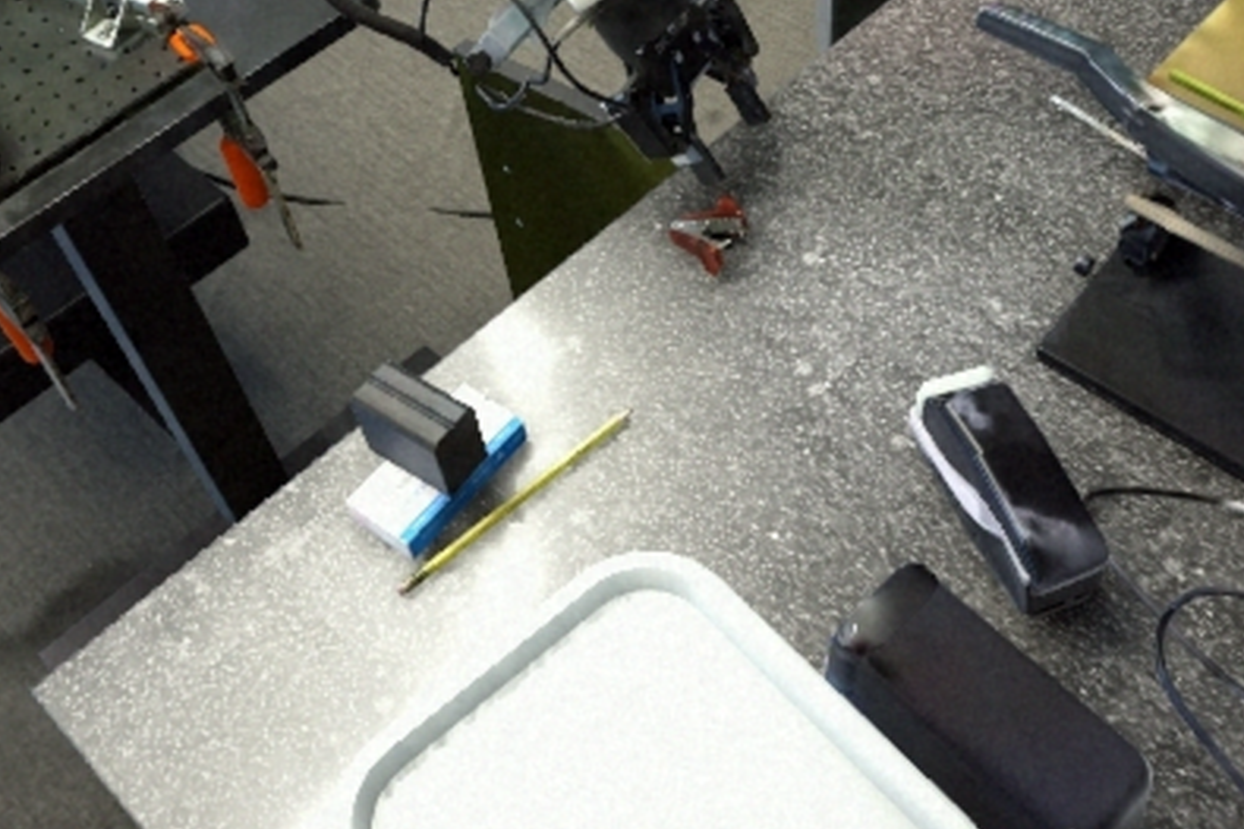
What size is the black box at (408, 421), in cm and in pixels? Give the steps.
Actual size ≈ 9.3 cm
Edges: (355, 389), (481, 465)
Apparent size = sqrt((481 - 355)^2 + (465 - 389)^2) = 147 px
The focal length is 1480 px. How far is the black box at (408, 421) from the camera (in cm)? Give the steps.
Depth = focal length * actual size / apparent size = 1480 * 9.3 / 147 = 93.6 cm
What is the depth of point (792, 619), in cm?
89.2
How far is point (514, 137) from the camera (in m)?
1.337
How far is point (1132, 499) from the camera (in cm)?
92.9
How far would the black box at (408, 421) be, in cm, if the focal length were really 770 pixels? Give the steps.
Depth = focal length * actual size / apparent size = 770 * 9.3 / 147 = 48.7 cm
